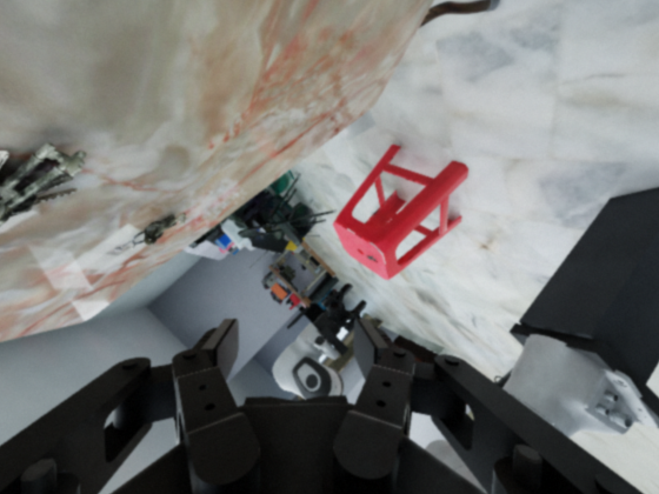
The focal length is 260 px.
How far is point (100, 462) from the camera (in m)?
0.072
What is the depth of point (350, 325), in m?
0.795
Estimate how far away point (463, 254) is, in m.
1.360
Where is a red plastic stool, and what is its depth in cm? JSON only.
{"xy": [452, 173], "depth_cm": 94.1}
